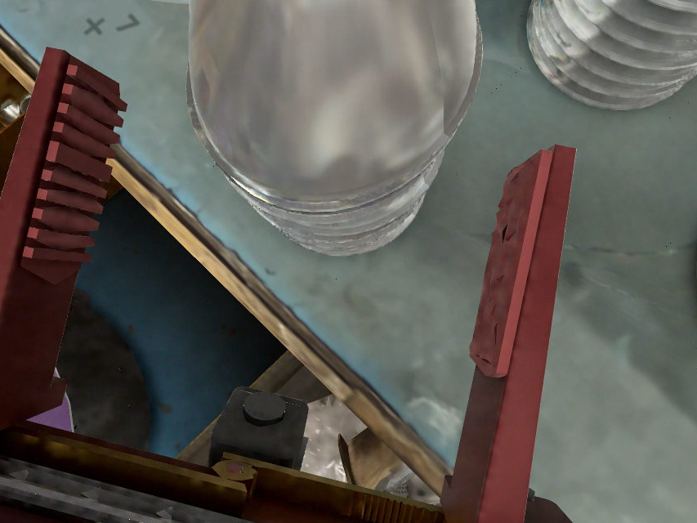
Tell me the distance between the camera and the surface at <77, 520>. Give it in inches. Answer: 3.3
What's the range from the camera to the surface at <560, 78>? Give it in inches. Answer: 8.1
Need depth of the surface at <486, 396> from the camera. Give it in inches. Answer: 3.7
